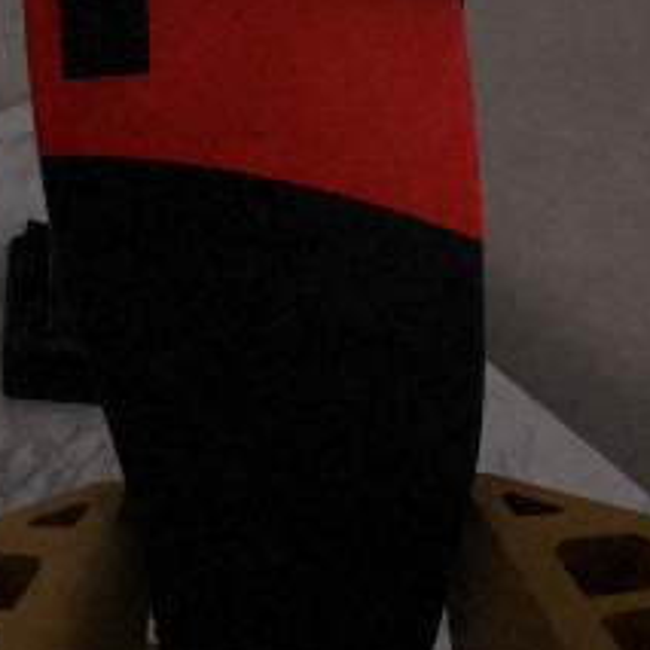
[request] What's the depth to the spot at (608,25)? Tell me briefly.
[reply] Maybe 45.5 cm.
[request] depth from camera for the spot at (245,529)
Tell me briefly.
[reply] About 7.4 cm.
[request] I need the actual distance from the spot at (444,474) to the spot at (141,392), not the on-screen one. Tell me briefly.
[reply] ~3.1 cm
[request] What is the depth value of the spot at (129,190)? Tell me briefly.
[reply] The camera is 6.2 cm from the spot at (129,190).
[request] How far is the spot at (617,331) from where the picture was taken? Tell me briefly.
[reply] I'd estimate 56.3 cm.
